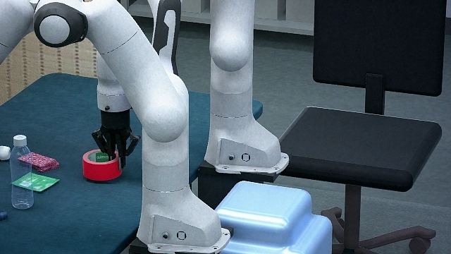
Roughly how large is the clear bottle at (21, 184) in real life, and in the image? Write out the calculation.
True span ≈ 16.2 cm
Edges: (20, 146), (22, 208)
Span in the image = √((22 - 20)² + (208 - 146)²) = 62 px
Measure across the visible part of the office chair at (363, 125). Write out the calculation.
True span ≈ 48.8 cm
Edges: (291, 123), (441, 129)
Span in the image = √((441 - 291)² + (129 - 123)²) = 150 px
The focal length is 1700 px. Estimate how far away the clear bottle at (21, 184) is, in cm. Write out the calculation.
Distance from the camera = focal length · true span / span in the image = 1700 · 16.2 / 62 = 444.2 cm
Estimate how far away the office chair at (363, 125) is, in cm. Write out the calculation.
Distance from the camera = focal length · true span / span in the image = 1700 · 48.8 / 150 = 553.1 cm
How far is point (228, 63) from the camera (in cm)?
429.7
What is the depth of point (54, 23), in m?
3.777
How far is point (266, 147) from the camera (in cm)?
443.8
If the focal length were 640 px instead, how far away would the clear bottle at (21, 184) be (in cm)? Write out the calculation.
Distance from the camera = focal length · true span / span in the image = 640 · 16.2 / 62 = 167.2 cm
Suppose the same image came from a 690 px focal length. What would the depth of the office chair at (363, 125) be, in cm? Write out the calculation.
Distance from the camera = focal length · true span / span in the image = 690 · 48.8 / 150 = 224.5 cm
